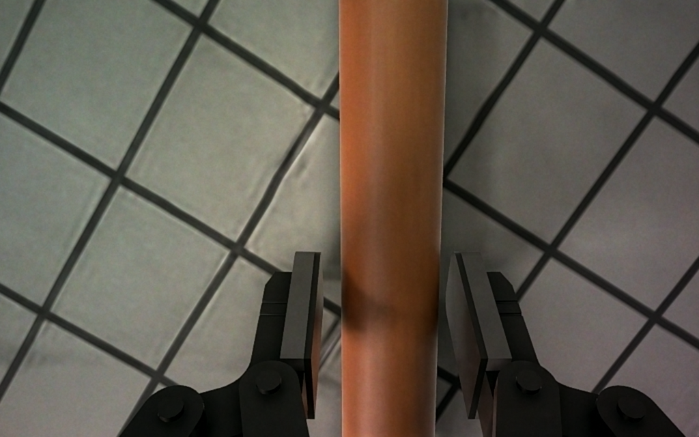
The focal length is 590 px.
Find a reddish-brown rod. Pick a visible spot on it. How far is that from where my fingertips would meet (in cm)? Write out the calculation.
Where the fingertips would meet: pixel (386, 291), depth ≈ 15.5 cm
Reddish-brown rod: pixel (410, 65), depth ≈ 13.1 cm
Forward = object depth − fingertip depth = 13.1 − 15.5 = -2.4 cm
Right of the fingertips ≈ 0.4 cm
Down from the fingertips ≈ -5.4 cm
Straight-line distance = √(forward² + right² + down²) = √((-2.4)² + 0.4² + (-5.4)²) = 5.9 cm
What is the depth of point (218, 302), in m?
0.17
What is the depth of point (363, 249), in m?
0.14
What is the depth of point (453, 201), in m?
0.16
